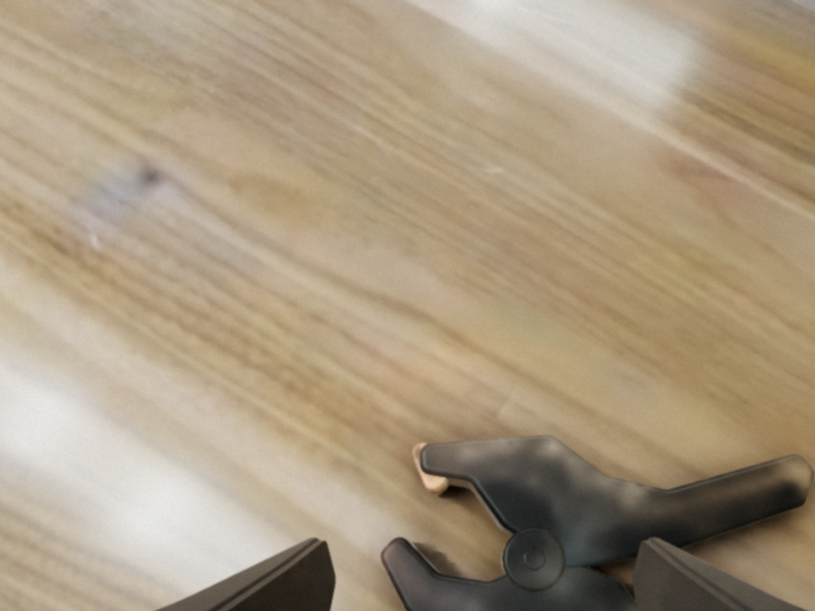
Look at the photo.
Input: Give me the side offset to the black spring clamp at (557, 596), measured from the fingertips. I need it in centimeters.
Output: Right: 1.9 cm
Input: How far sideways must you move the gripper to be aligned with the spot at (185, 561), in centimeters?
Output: Left: 8.8 cm
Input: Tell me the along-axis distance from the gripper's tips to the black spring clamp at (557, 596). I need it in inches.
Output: Approximately 1.2 in
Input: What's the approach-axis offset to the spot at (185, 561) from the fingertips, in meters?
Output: Approximately 0.048 m
